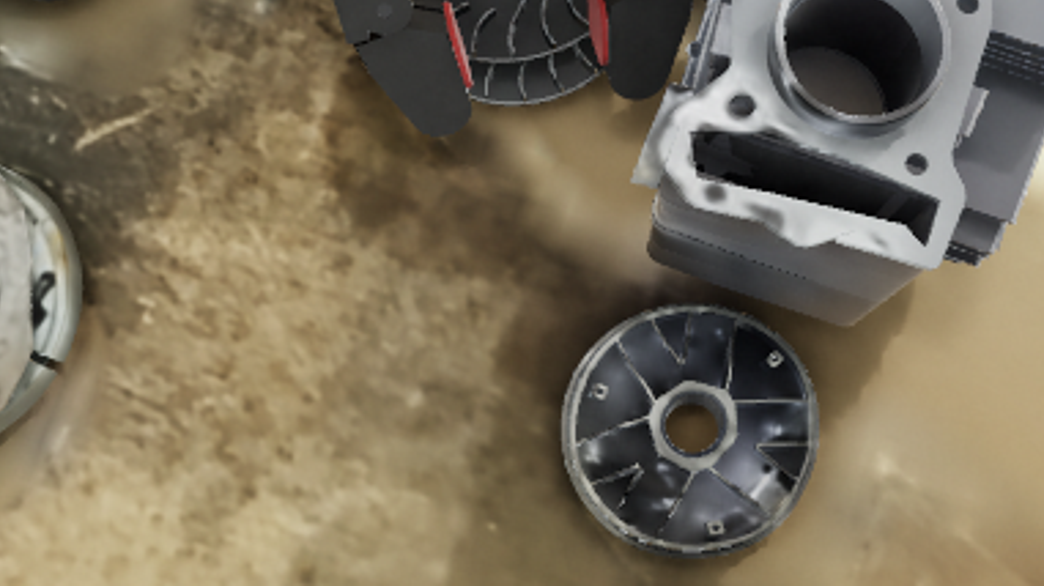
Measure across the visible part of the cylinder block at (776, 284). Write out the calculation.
Physical size ≈ 9.2 cm
Edge pixels: (649, 237), (862, 317)
Size in pixels = sqrt((862 - 649)^2 + (317 - 237)^2) = 228 px
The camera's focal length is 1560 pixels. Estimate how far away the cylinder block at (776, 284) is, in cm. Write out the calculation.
Depth = focal length * physical size / size in pixels = 1560 * 9.2 / 228 = 62.9 cm
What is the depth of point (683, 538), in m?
0.63
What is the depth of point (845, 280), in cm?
56.4
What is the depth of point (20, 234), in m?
0.62
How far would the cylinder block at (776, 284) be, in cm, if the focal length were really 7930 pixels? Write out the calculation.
Depth = focal length * physical size / size in pixels = 7930 * 9.2 / 228 = 320.0 cm
